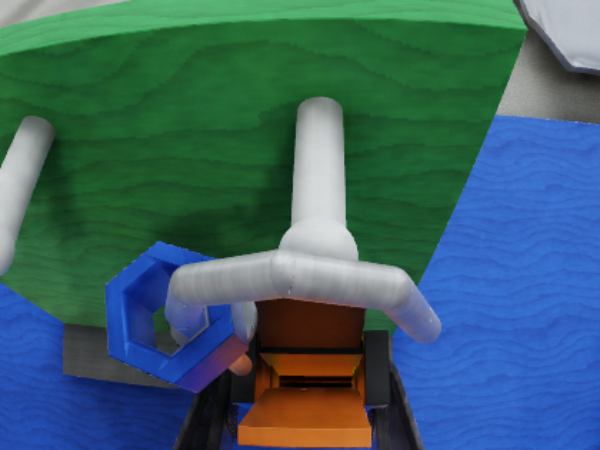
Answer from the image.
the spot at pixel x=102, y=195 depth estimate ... 101 millimetres.
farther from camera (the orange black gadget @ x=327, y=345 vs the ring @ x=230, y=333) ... The orange black gadget.
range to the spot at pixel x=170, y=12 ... 61 millimetres.
